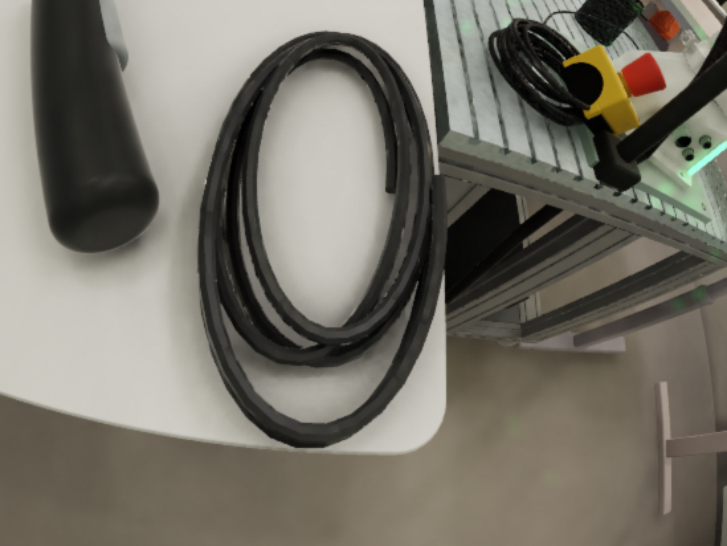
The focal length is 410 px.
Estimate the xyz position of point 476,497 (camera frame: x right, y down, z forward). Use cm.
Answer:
(29.6, 60.0, 95.6)

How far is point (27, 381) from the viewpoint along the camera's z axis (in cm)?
10.5

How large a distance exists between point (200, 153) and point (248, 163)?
33 mm

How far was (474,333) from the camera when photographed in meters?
0.951

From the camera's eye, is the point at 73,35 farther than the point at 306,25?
No

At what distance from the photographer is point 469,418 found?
1032 millimetres

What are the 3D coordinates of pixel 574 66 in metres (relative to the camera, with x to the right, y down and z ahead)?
(0.206, -0.199, 0.330)

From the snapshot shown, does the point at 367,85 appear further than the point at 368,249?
Yes

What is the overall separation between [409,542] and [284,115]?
102.4 cm

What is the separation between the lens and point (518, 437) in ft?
3.459

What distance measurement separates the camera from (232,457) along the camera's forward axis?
82.4 cm

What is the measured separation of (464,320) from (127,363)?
2.524 feet

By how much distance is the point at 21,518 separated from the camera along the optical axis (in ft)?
1.942

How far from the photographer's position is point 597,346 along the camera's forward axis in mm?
1211

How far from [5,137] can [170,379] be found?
0.133 metres

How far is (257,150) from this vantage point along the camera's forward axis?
0.142 meters

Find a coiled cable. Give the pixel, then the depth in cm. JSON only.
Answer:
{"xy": [253, 118], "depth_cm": 14.6}

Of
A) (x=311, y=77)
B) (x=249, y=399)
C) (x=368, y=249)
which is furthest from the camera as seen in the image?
(x=311, y=77)

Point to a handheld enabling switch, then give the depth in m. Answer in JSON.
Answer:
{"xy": [82, 33], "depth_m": 0.113}
